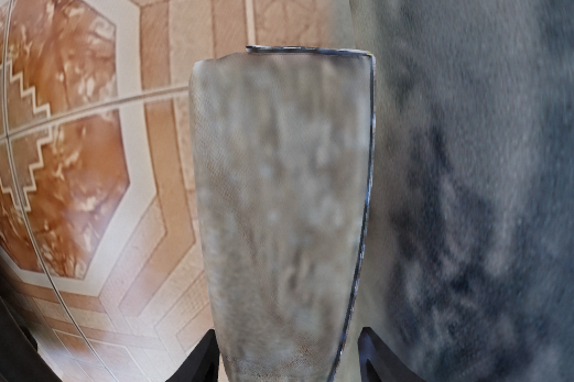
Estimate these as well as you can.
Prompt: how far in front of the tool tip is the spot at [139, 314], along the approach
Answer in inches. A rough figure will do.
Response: 2in along the approach axis.

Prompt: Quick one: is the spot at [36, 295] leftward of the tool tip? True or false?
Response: True.

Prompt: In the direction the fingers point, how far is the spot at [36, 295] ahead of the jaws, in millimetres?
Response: Roughly 46mm.

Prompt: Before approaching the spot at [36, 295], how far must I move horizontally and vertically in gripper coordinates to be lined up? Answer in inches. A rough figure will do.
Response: Move 11in left and 4in down.

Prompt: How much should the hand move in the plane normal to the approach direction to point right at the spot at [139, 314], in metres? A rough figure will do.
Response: It's 0.13m left and 0.08m down in the gripper's frame.

